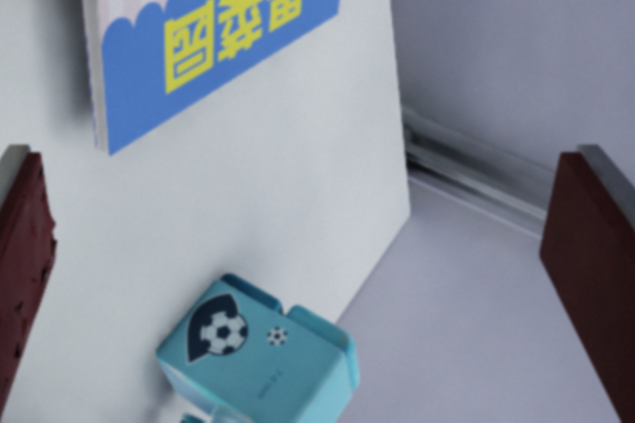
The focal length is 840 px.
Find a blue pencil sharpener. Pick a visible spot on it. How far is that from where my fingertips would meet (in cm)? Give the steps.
Where the fingertips would meet: at (301, 204), depth ~ 14.2 cm
Blue pencil sharpener: at (311, 362), depth ~ 37.9 cm
Forward = object depth - fingertip depth = 37.9 - 14.2 = 23.7 cm
Right of the fingertips ~ 1.8 cm
Down from the fingertips ~ 7.9 cm
Total distance = sqrt(forward**2 + right**2 + down**2) = sqrt(23.7**2 + 1.8**2 + 7.9**2) = 25.0 cm
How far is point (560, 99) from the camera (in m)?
0.52
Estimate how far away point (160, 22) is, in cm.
26.7
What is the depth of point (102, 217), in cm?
32.3
